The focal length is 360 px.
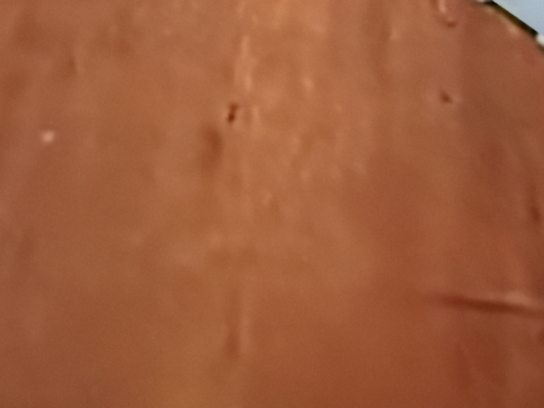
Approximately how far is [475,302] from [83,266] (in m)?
0.122

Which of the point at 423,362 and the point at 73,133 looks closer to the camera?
the point at 423,362

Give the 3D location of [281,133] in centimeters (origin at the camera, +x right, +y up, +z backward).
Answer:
(0.3, 2.4, -12.3)

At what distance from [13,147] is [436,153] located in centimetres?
14.6

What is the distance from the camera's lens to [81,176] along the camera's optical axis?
0.401 feet

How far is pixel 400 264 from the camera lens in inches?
4.37

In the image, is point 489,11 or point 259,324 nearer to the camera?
point 259,324

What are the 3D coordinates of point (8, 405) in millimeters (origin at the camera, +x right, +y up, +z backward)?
(-78, -59, -105)

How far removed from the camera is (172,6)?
138 mm

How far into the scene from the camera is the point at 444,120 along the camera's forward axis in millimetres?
122

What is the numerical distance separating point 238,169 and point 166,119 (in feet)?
0.106

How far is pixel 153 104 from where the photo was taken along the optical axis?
128 millimetres

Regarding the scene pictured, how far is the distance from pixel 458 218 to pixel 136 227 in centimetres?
10.4

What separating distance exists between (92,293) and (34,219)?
0.108 feet

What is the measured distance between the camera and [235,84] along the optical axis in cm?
12.9

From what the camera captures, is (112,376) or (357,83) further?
(357,83)

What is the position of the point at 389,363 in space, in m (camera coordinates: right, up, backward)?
(0.034, -0.046, -0.104)

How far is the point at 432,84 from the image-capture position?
12.6cm

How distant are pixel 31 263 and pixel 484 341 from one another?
14.2 centimetres

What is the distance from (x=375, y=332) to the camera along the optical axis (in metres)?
0.106

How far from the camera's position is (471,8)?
5.22 inches
